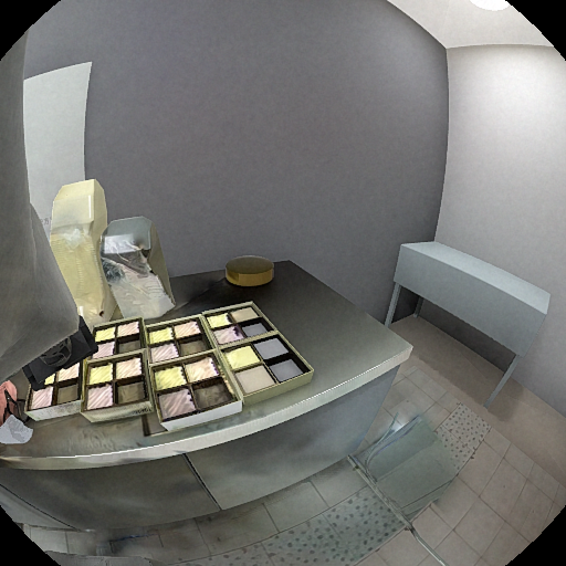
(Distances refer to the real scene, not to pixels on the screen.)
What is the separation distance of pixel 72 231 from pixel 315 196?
3.704ft

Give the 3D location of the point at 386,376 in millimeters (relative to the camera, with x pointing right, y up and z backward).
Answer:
(324, -293, -693)

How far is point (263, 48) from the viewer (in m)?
0.795

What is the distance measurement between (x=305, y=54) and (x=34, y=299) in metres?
1.450

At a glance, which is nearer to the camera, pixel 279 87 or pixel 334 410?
pixel 334 410

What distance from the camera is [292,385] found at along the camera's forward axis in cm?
52.7

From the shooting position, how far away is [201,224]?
1058 mm

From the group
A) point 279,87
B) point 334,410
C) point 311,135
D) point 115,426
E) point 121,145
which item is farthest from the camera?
point 311,135

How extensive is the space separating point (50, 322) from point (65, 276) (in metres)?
0.779

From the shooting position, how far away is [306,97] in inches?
39.56

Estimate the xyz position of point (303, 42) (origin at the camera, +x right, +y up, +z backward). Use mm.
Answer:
(105, 1237, -845)

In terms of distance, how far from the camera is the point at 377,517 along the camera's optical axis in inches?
27.38

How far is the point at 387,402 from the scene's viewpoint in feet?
4.425

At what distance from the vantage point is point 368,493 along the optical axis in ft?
2.696

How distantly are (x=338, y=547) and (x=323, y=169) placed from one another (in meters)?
1.819

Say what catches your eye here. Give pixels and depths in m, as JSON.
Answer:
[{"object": "cake box", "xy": [174, 385], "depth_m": 0.480}, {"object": "bag", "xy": [134, 242], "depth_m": 0.638}]

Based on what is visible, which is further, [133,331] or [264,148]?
[264,148]

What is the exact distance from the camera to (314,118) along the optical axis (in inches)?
42.29
